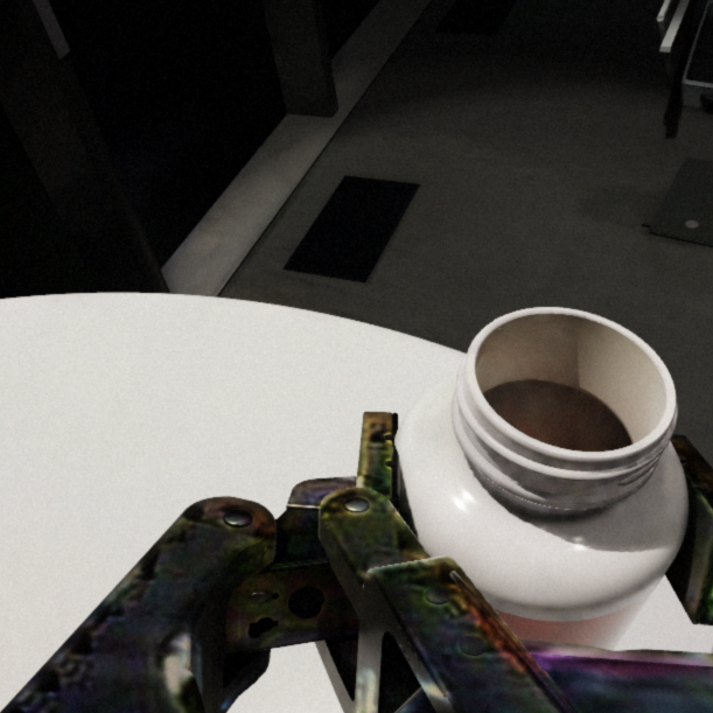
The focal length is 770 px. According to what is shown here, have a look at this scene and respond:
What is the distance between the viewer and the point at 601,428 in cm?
16.6

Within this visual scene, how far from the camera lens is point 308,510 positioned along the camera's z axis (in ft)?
0.422

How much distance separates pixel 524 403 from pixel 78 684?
115mm

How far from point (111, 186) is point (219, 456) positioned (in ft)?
4.835

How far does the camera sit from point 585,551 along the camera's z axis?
0.125 m

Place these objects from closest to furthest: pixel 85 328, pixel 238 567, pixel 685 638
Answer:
1. pixel 238 567
2. pixel 685 638
3. pixel 85 328

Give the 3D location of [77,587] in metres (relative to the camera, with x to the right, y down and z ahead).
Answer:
(-0.104, 0.086, 0.286)

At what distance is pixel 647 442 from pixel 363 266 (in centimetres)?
194.6

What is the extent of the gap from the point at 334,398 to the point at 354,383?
1.1 centimetres

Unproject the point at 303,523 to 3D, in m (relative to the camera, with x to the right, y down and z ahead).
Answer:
(-0.009, 0.027, 0.125)

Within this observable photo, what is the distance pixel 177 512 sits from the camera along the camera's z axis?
11.90 inches

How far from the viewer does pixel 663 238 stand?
195.8 centimetres

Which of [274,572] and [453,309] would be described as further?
[453,309]

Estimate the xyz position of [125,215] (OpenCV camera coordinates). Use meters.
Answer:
(-0.510, -0.311, 1.715)

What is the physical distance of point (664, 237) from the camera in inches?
77.19

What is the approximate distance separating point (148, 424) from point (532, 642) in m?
0.267

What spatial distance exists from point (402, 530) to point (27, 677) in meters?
0.210

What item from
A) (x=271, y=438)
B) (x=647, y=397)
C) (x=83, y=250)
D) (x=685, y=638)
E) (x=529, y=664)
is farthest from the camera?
(x=83, y=250)

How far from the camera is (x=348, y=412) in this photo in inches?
12.75

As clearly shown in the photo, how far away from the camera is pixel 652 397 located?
131mm

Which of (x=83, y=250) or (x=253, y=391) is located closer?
(x=253, y=391)

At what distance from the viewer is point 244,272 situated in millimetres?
2104

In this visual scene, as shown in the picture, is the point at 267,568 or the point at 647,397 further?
the point at 647,397
